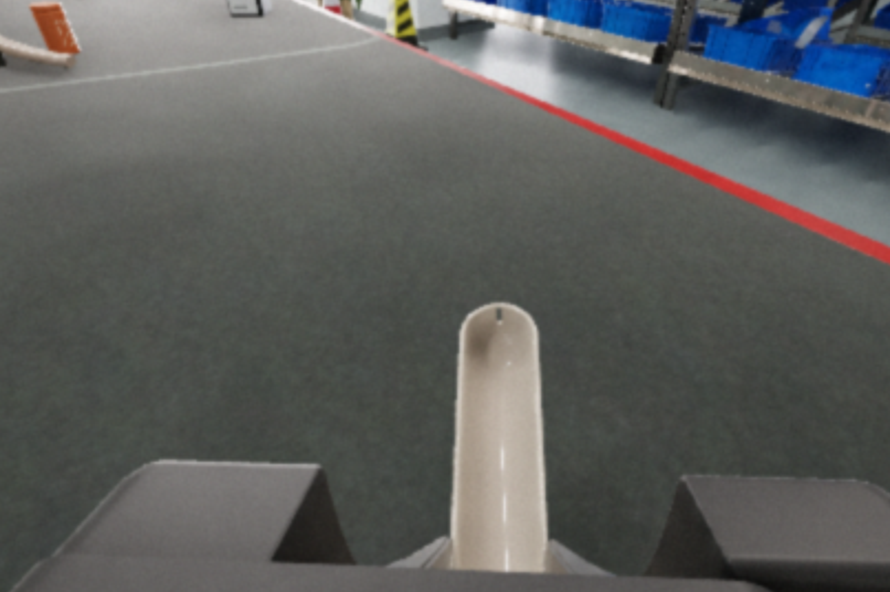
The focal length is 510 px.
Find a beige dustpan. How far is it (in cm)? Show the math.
Pixel: (482, 524)
Endpoints: (455, 437), (543, 437)
Size in pixels = 543 - 455 = 88 px
Real size ≈ 2.8 cm
Depth = focal length · real size / size in pixels = 510 · 2.8 / 88 = 16.2 cm
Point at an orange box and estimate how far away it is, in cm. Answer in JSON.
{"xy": [45, 16], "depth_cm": 85.7}
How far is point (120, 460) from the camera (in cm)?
27.5
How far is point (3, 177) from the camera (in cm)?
53.1
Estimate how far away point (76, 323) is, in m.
0.359
